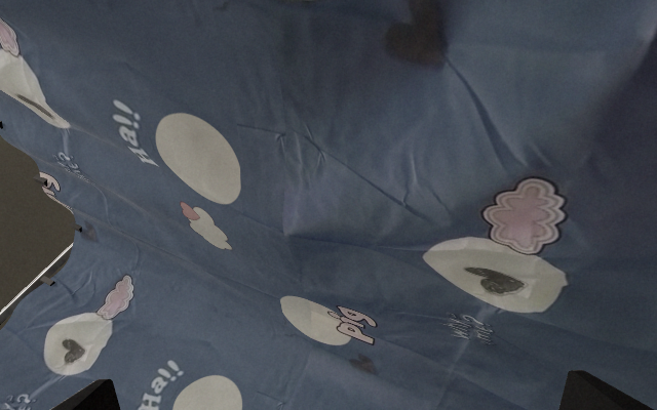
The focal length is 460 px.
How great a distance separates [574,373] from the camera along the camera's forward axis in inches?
3.82

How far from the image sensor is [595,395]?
89 mm

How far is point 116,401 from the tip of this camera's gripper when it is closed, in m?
0.05

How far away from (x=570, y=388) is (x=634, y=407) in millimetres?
18

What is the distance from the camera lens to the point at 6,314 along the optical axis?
951 mm

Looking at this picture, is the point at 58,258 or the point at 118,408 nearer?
the point at 118,408

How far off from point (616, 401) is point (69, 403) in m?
0.10

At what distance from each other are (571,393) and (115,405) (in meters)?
0.10

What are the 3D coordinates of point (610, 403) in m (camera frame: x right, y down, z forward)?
(0.052, 0.037, 0.085)

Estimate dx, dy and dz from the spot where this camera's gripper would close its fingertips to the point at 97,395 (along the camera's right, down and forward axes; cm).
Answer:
(-5.0, -0.4, -0.9)

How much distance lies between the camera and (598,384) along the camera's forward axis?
9.1cm

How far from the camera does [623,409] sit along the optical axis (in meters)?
0.08

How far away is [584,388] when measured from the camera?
3.67 inches

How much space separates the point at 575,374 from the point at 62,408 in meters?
0.10

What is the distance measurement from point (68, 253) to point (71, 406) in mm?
1104

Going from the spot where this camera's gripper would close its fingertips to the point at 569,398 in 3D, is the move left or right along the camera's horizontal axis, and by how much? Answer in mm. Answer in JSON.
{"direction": "right", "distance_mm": 49}

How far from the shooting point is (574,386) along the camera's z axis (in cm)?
9.7

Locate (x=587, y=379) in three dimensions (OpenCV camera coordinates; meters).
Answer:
(0.053, 0.035, 0.093)

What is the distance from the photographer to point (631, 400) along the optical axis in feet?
0.28

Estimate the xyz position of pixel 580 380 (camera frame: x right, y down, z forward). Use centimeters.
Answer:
(5.2, 3.6, 9.5)

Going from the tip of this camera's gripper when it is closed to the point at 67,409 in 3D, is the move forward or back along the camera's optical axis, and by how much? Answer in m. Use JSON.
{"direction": "back", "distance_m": 0.017}

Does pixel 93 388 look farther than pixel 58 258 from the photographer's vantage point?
No

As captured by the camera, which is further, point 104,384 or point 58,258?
point 58,258

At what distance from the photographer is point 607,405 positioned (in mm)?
86

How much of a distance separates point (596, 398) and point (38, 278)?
114.5 centimetres
